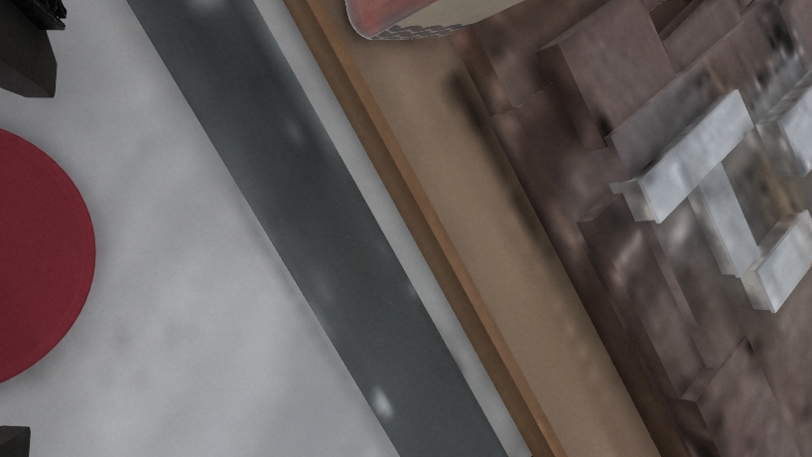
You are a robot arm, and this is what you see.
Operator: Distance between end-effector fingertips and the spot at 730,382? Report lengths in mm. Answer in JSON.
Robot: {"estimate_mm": 321}
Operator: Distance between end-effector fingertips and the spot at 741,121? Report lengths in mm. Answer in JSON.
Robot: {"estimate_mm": 331}
